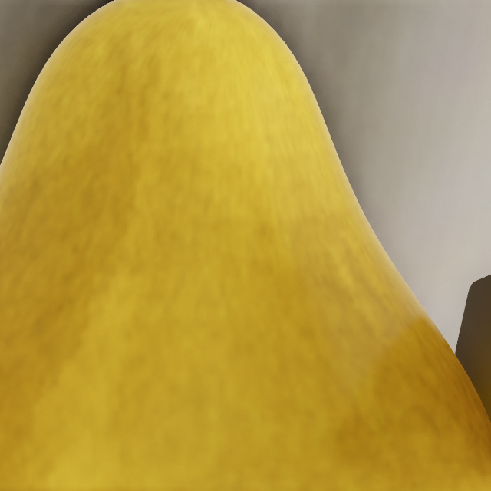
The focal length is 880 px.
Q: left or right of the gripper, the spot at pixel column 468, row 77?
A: Right
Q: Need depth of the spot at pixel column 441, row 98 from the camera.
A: 12.1 cm
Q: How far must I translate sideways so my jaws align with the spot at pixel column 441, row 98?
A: Right: 3.9 cm
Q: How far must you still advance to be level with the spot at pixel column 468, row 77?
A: 2.7 cm
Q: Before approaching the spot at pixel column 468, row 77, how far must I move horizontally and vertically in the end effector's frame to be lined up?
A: Right: 4.2 cm, then up: 2.1 cm
